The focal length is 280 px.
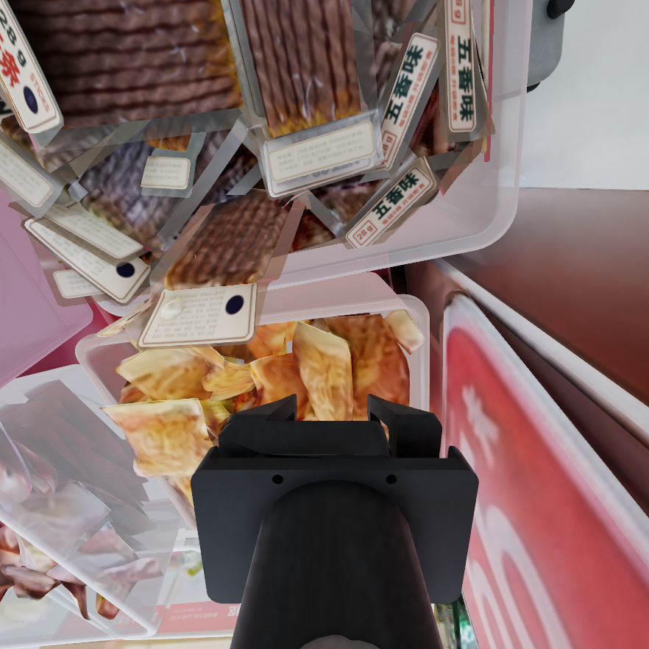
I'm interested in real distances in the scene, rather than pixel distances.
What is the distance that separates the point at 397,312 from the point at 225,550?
0.568 feet

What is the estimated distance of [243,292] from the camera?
133 millimetres

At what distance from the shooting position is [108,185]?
0.590ft

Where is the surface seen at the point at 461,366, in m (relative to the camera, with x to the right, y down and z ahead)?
(0.095, 0.029, 0.192)

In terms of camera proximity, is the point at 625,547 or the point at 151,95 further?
the point at 151,95

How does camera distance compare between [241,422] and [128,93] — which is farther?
[128,93]

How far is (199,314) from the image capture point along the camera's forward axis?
0.14 m

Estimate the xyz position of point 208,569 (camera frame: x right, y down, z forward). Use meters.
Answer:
(-0.045, 0.095, 0.110)

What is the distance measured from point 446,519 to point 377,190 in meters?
0.18

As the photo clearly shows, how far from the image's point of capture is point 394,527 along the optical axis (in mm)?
88

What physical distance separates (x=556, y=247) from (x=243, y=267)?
22.5 centimetres

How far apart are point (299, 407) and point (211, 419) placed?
4.79 inches

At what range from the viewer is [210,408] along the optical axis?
0.32 meters

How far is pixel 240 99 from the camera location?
0.15 meters

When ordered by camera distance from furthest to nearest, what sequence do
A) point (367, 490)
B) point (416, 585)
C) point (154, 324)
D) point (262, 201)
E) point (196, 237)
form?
1. point (262, 201)
2. point (196, 237)
3. point (154, 324)
4. point (367, 490)
5. point (416, 585)

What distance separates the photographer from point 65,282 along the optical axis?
18.8cm

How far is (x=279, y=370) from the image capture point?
226 mm
